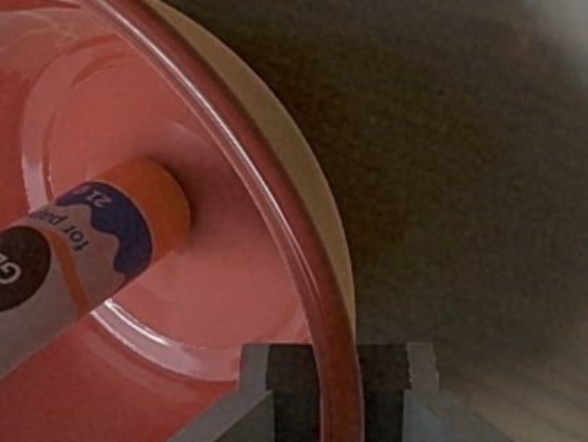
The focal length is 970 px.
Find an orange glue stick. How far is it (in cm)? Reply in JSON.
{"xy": [55, 266], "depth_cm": 19.9}
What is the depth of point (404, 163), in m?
0.222
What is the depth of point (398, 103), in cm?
21.7
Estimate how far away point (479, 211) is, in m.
0.218
